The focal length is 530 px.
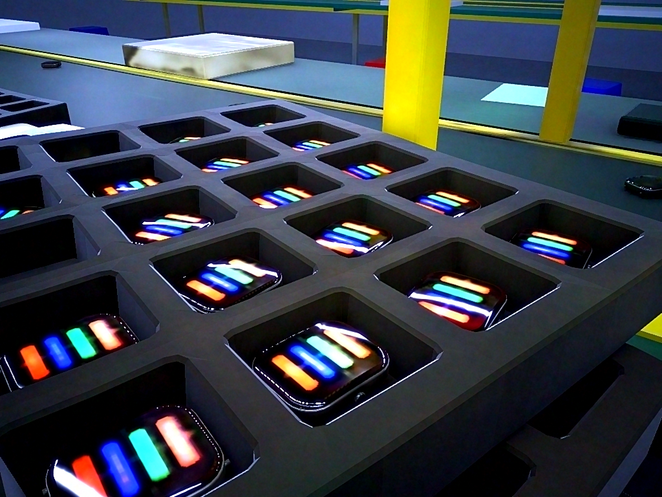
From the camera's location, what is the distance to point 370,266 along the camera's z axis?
251mm

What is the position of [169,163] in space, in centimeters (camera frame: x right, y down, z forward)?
(-11.5, -6.1, 38.1)

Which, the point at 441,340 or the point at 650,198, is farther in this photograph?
the point at 650,198

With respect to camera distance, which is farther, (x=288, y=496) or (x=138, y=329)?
(x=138, y=329)

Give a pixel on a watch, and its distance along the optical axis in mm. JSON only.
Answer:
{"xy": [653, 184], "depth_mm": 633}

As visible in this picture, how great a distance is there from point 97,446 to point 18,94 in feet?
3.17

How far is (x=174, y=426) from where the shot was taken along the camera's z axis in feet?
0.59

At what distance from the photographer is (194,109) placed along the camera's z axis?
102.5cm

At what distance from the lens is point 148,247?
26.9cm

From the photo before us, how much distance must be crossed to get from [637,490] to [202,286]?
23.4cm

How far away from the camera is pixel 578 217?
0.30 metres

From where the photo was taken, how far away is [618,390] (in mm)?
230

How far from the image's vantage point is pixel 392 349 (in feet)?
0.71

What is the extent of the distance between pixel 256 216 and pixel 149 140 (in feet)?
0.58

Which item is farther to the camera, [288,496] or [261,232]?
[261,232]

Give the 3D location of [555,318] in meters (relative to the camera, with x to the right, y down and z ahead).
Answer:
(0.087, 0.027, 0.209)

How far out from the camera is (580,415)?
0.829ft

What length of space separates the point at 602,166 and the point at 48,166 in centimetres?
67.3
